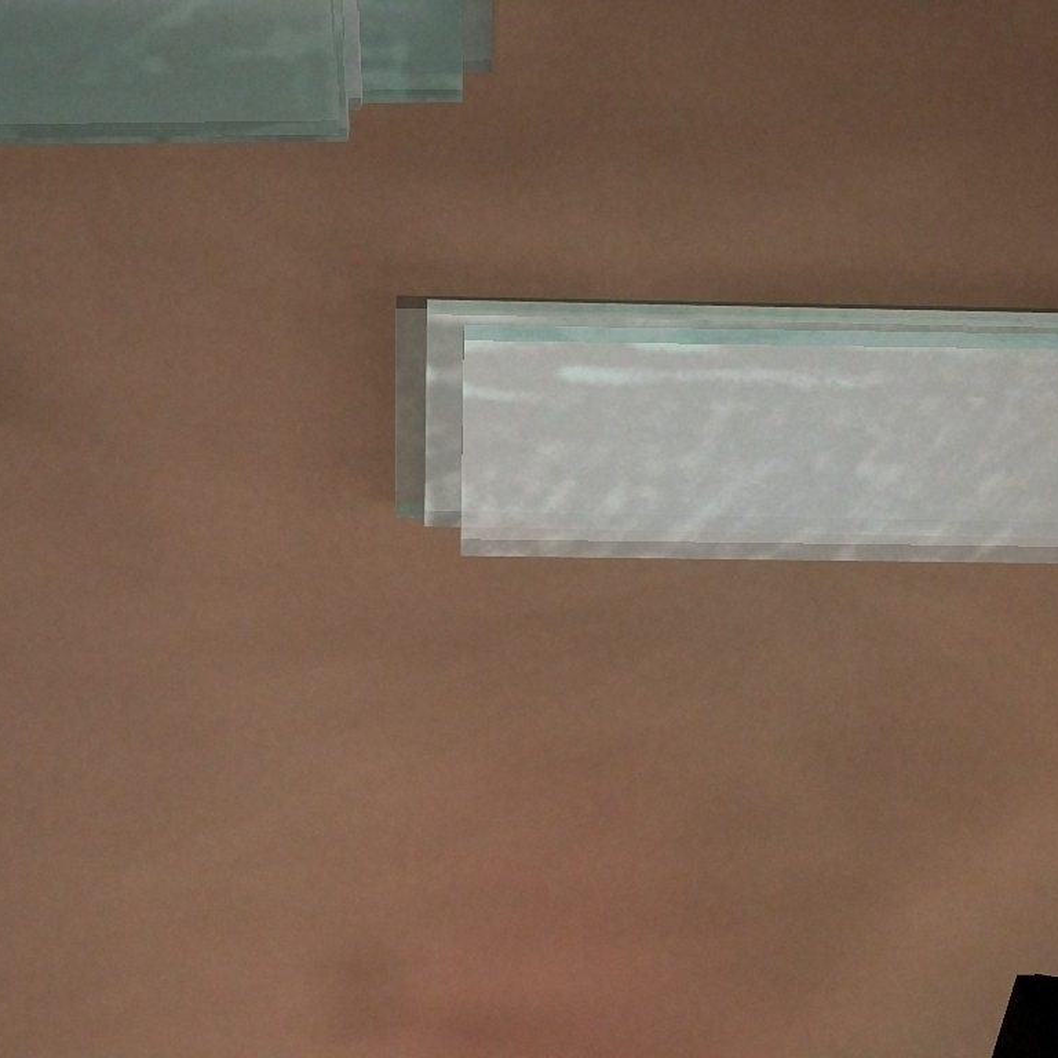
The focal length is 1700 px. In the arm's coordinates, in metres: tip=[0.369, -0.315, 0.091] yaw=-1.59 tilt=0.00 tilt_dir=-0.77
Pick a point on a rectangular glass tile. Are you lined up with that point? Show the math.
Rectangular glass tile: at (1027, 469)
Going straight down, the gripper lands at: (343, 394)
Gap right in the image: about 0.073 m
Gap up in the image: about -0.004 m
Image right, in the arm's axes = (cos(yaw), sin(yaw)) = (cos(-1.59), sin(-1.59)) = (-0.019, -1.000)
Image up, in the arm's axes = (-sin(yaw), cos(yaw)) = (1.000, -0.019)
Move = gap right * image right + gap up * image up = 0.073 * (-0.019, -1.000) + (-0.004) * (1.000, -0.019) = (-0.005, -0.073) m
New position = tip + move = (0.369, -0.315) + (-0.005, -0.073) = (0.364, -0.388) m
Distance to move = sqrt((-0.005)^2 + (-0.073)^2) = 0.073 m
Lined up (within 0.02 m)? 0.073 >= 0.02, so no
